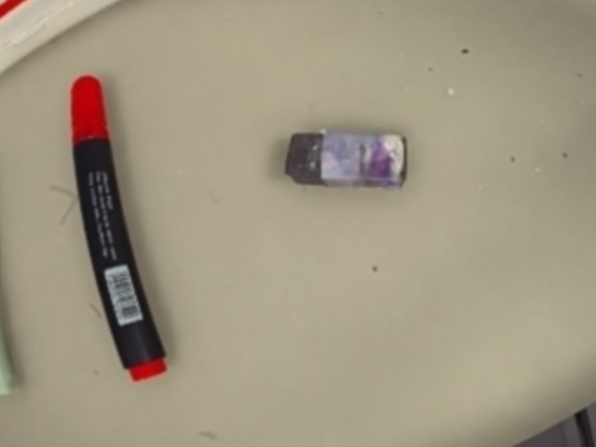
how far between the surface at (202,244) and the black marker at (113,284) 3.8 centimeters
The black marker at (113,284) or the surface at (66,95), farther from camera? The surface at (66,95)
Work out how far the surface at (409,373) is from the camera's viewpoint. 13.7 centimeters
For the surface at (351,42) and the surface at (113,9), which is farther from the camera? The surface at (113,9)
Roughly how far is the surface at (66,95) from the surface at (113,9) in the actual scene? 4.9 centimeters
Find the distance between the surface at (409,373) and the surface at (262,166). 9.4 centimeters
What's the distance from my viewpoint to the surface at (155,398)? 15.1 centimeters
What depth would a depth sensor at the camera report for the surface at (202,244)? 15.4 centimeters
